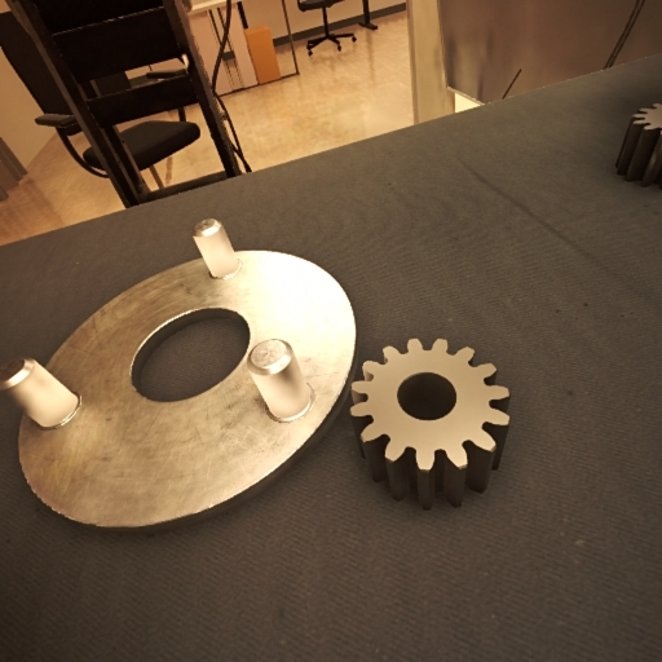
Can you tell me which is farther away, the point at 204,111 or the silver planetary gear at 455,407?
The point at 204,111
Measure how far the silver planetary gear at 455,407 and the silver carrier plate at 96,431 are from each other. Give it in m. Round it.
About 0.12 metres
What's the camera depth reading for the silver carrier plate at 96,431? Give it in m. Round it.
About 0.14 metres
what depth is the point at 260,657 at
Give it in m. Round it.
About 0.09 metres
